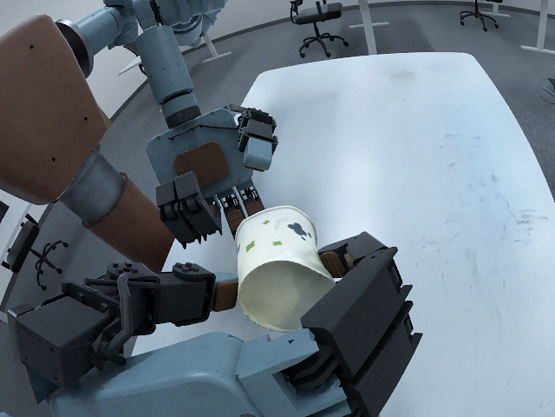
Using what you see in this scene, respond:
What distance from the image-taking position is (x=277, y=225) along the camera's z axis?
0.605ft

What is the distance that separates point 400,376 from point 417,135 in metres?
0.518

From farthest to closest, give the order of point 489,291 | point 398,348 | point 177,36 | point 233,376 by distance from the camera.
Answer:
1. point 177,36
2. point 489,291
3. point 398,348
4. point 233,376

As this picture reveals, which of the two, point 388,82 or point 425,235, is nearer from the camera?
point 425,235

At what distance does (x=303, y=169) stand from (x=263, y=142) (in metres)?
0.321

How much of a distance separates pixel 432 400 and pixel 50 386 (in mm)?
370

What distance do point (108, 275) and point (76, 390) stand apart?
55 millimetres

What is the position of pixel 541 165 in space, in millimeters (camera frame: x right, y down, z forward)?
(1535, -250, 1019)

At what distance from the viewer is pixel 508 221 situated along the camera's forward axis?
12.72 inches

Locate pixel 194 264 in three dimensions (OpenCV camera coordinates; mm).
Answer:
(-49, 33, 152)

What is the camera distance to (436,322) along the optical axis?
0.963ft

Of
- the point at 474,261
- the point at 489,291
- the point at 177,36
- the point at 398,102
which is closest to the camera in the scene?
the point at 489,291

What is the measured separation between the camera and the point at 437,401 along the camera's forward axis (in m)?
0.232

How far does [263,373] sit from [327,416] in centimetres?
2.5

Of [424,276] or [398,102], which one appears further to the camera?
[398,102]

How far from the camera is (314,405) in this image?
0.202 ft

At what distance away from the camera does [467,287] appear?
0.987ft

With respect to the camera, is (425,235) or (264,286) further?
(425,235)

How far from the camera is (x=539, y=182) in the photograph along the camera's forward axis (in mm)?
329

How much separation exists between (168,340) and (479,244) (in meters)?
0.532

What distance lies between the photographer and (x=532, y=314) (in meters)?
0.236

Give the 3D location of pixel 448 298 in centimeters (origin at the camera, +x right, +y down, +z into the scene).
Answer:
(23.5, 12.3, 30.5)

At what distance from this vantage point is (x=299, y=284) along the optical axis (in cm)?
15.3
